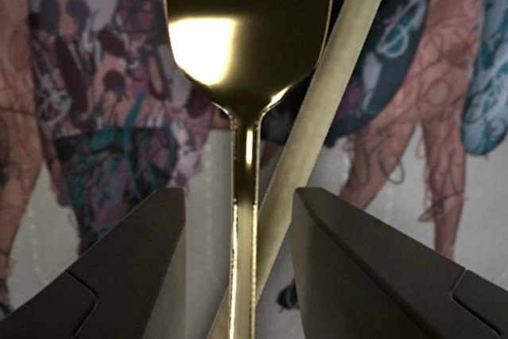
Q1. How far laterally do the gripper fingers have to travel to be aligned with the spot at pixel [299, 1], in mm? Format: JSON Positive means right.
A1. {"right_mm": 10}

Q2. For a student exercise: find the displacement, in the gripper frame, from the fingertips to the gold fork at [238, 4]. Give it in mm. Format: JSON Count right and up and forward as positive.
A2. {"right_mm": 0, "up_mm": 30, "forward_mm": 14}

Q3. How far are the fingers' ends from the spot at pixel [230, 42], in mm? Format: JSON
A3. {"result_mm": 28}

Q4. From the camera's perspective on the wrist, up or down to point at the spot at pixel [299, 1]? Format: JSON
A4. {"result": "up"}

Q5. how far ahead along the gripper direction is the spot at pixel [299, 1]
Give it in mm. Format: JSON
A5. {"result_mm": 14}

